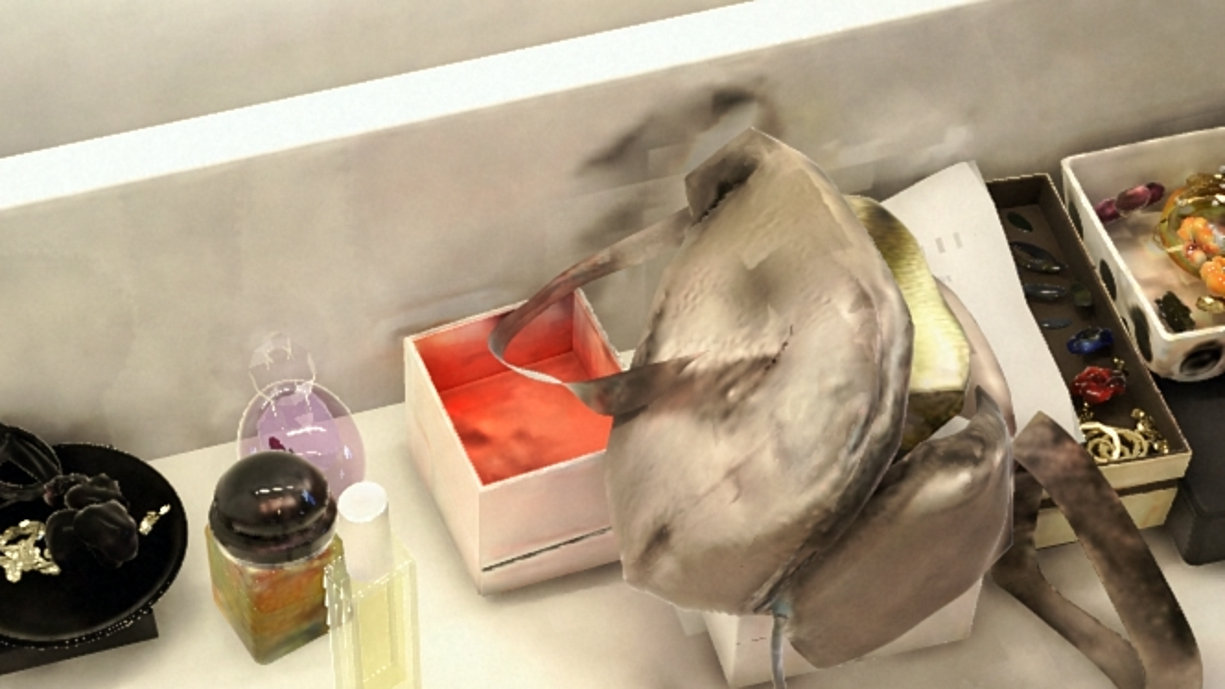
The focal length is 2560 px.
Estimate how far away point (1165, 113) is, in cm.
105.9
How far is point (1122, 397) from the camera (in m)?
1.00
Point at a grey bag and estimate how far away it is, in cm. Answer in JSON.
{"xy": [818, 503], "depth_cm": 85.0}
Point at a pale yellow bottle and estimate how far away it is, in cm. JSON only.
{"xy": [385, 686], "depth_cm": 94.2}
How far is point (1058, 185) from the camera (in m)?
1.07
